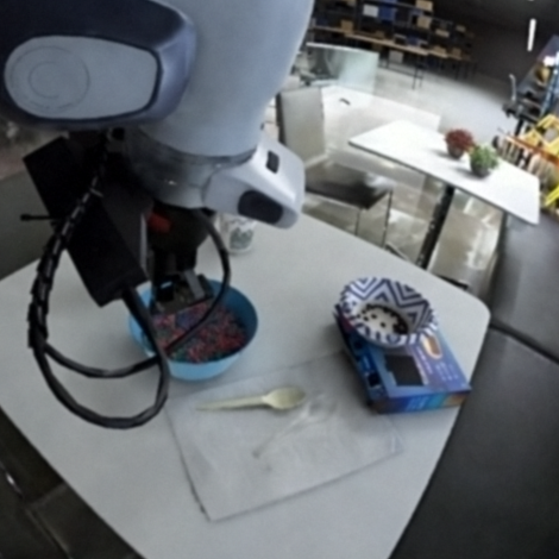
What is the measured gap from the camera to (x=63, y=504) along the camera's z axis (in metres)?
0.994

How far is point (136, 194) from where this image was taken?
10.26 inches

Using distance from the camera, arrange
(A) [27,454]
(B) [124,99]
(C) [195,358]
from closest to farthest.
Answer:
(B) [124,99]
(C) [195,358]
(A) [27,454]

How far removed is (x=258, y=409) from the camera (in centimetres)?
53.3

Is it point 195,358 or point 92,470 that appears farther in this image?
point 195,358

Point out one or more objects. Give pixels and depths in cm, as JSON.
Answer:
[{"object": "blue box", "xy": [419, 389], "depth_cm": 55.3}, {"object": "zigzag patterned bowl", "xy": [420, 326], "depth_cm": 61.6}, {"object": "chair", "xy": [296, 131], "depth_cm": 200.7}, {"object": "white rectangular sheet", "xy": [256, 466], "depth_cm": 46.5}, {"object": "blue bowl", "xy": [236, 301], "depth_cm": 62.0}]

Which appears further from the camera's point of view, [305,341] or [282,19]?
[305,341]

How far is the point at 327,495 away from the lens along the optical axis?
17.77 inches

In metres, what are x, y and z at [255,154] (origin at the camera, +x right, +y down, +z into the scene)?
(-0.014, -0.083, 0.272)

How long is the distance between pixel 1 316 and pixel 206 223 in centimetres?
51.2

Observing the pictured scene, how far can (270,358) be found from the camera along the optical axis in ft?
2.010

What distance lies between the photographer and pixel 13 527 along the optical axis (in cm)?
89.0

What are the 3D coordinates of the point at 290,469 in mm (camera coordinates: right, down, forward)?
(20, 224, 470)

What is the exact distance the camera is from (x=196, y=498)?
0.419 meters

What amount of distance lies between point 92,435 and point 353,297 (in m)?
0.428

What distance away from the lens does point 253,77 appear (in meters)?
0.200

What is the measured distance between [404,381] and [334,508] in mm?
203

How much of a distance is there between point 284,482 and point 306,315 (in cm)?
30.5
